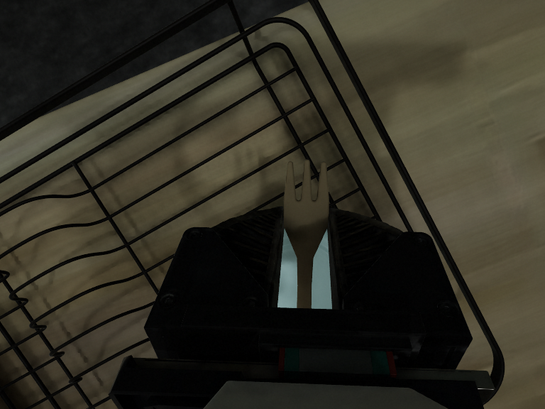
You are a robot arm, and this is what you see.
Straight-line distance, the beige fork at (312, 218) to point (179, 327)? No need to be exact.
10 centimeters
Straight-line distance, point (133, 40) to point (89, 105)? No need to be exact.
97 centimeters
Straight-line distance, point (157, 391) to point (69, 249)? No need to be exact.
28 centimeters
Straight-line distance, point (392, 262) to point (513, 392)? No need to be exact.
29 centimeters
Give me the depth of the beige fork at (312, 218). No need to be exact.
20 centimeters
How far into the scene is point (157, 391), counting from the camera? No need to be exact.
9 centimeters
